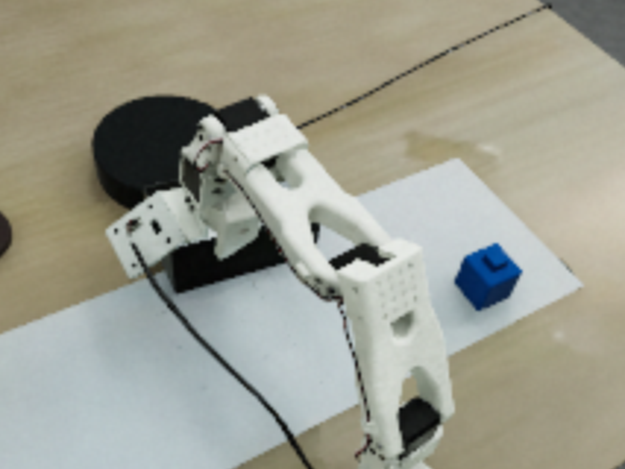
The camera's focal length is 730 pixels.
1. which one is more distant the surface at (468,171) or the blue block at pixel (488,271)
The surface at (468,171).
2. which one is more distant the surface at (253,80) or the surface at (315,423)
The surface at (253,80).
3. which one is more distant the surface at (45,449) or the surface at (347,42)
The surface at (347,42).
4. Straight-line distance, the surface at (468,171) to the blue block at pixel (488,271)?
0.188 metres.
5. What depth does the camera see the surface at (63,282) at?
0.679 metres.
